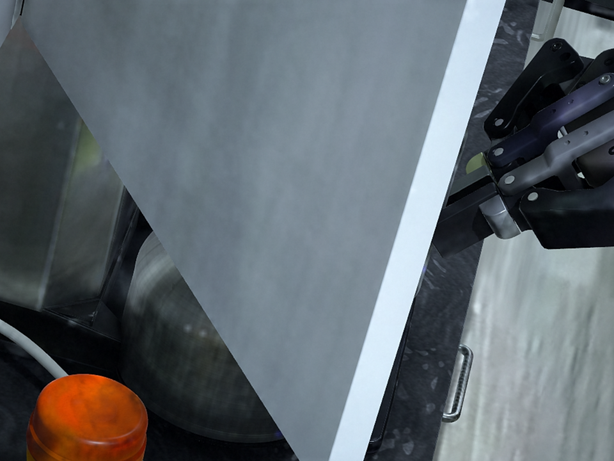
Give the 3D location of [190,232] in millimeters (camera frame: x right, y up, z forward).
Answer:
(-57, -1, 1413)

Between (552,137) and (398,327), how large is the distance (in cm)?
11.0

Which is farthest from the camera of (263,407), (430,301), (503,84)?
(503,84)

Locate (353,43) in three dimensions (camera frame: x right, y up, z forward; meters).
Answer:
(0.020, 0.081, 1.253)

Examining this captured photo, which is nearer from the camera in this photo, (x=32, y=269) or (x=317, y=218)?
(x=317, y=218)

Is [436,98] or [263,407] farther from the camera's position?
[263,407]

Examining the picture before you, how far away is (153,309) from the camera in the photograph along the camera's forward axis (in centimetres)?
201.5

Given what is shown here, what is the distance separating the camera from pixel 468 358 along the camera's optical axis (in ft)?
7.978

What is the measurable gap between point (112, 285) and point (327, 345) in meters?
0.881

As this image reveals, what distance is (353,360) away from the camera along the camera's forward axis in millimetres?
1276

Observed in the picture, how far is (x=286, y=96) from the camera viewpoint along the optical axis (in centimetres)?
131.2

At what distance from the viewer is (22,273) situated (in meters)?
2.053

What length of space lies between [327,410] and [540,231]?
129 mm

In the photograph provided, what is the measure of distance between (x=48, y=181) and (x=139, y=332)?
0.126 meters

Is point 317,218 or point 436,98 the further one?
point 317,218

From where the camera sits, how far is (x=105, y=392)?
180.5 cm

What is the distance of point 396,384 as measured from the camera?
7.059ft

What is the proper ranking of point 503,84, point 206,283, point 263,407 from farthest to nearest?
point 503,84, point 263,407, point 206,283

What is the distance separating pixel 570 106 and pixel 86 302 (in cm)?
85.6

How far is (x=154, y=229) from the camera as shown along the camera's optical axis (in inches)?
57.10

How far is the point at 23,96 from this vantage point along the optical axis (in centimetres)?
197.2

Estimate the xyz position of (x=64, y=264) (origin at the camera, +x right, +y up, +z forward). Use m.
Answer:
(-0.173, -0.024, 2.054)

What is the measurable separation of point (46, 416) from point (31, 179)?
27.9 centimetres
